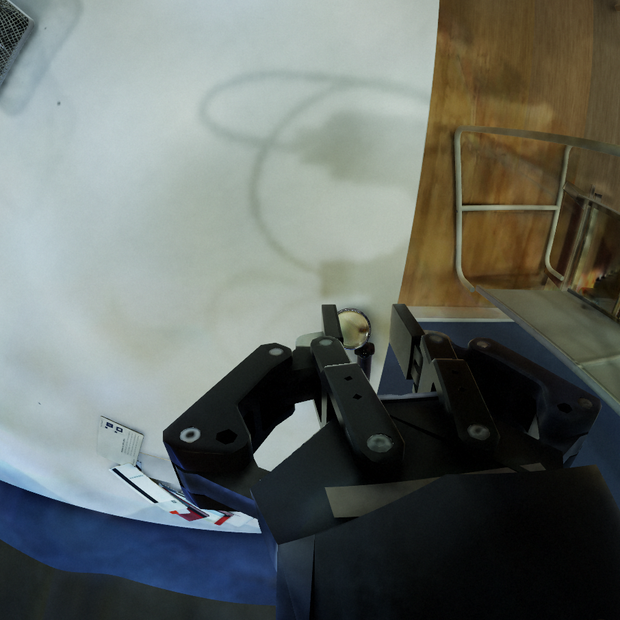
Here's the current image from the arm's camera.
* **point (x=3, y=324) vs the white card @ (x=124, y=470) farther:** The white card @ (x=124, y=470)
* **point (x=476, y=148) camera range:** 850 millimeters
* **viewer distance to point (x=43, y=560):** 333 millimeters
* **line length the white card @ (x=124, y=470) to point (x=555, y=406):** 447 millimeters
